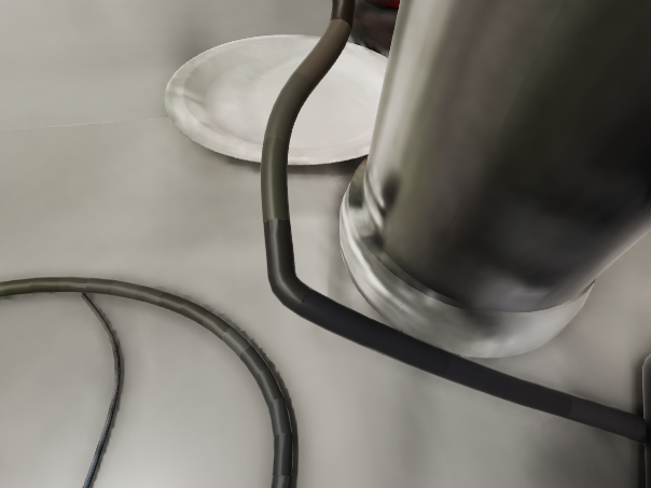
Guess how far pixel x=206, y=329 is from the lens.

189 millimetres

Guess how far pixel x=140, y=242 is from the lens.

222 millimetres

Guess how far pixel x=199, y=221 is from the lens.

236 millimetres

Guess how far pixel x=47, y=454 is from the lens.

149 millimetres

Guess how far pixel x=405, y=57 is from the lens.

131 millimetres

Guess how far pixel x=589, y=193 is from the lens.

110 millimetres

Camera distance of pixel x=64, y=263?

209 millimetres

